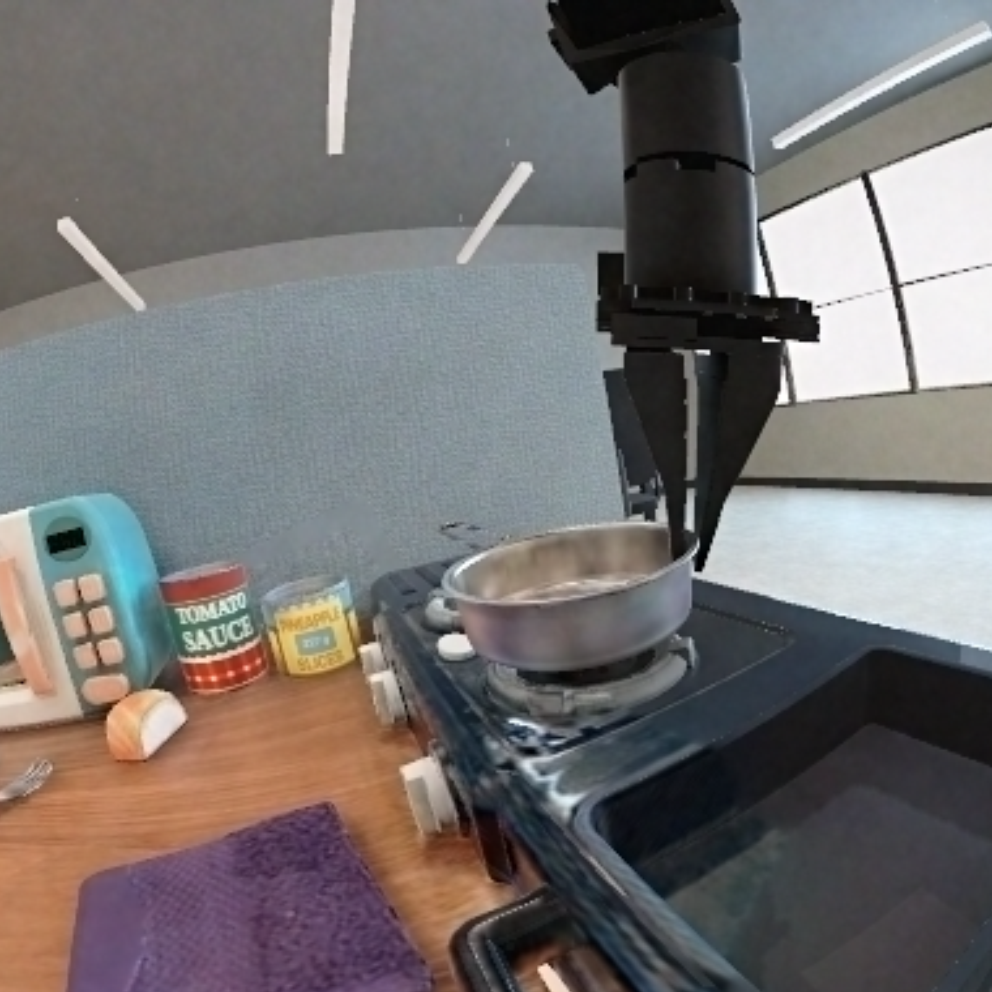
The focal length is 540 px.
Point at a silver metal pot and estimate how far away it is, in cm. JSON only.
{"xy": [546, 614], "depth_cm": 16.1}
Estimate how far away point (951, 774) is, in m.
0.112
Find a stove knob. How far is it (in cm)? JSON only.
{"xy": [421, 784], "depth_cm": 16.5}
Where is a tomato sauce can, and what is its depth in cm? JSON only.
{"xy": [212, 620], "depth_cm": 32.1}
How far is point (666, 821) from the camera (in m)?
0.124
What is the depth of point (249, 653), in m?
0.340
